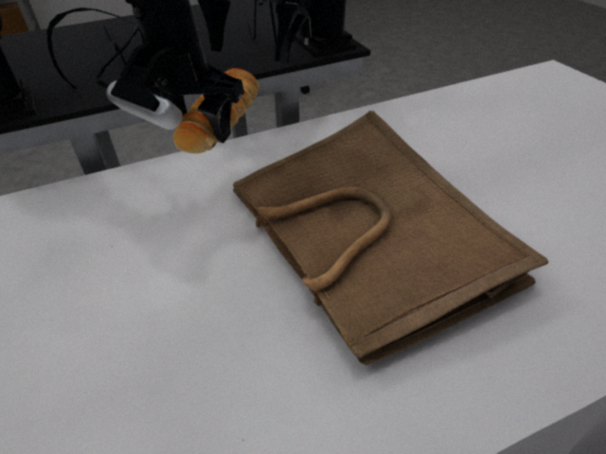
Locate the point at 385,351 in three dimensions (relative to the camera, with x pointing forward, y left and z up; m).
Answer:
(0.471, -0.089, -0.134)

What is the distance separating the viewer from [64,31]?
1000 mm

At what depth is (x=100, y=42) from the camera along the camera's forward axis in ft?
3.098

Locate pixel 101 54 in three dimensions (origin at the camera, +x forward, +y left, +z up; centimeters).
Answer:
(89.2, 42.0, 36.1)

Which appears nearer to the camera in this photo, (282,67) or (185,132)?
(185,132)

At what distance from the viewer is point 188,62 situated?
1.508 feet

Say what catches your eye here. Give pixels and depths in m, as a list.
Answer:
- brown bag (331, 216): 0.602 m

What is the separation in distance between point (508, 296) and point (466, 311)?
64 mm

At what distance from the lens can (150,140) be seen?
7.298 ft

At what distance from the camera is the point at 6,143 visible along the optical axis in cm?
70.5

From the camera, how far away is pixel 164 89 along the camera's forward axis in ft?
1.579

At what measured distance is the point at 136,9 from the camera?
41.4 cm

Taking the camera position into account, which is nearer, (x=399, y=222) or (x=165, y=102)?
(x=165, y=102)

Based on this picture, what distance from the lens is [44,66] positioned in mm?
852

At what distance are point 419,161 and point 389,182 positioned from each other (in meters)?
0.065

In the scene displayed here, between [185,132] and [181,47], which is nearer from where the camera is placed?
[181,47]

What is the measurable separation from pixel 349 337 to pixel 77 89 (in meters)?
0.664

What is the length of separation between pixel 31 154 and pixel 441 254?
7.428ft
